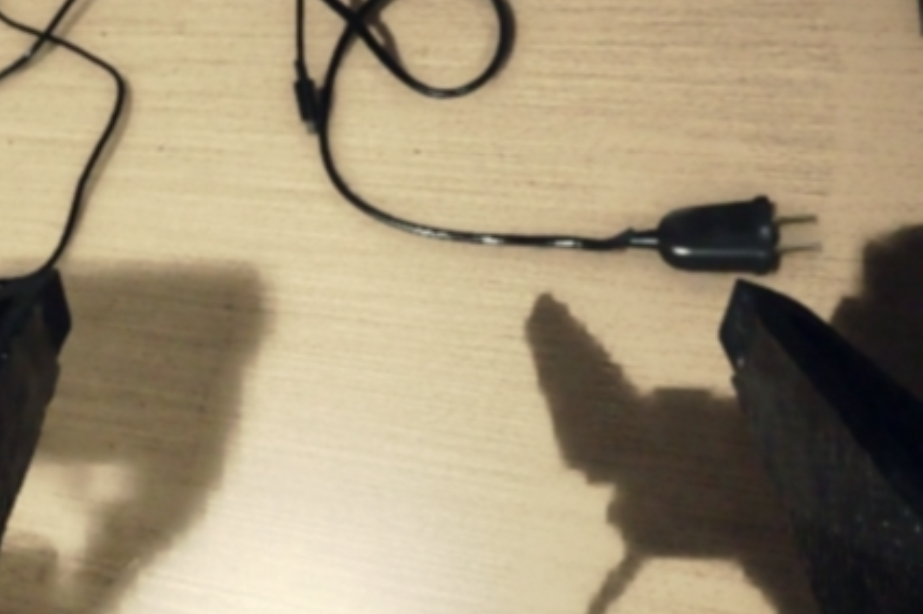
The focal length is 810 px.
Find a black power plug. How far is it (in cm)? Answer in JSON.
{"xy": [716, 247], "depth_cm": 28.1}
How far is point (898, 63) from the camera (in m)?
0.30
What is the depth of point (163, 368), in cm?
33.0
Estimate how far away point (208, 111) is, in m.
0.36
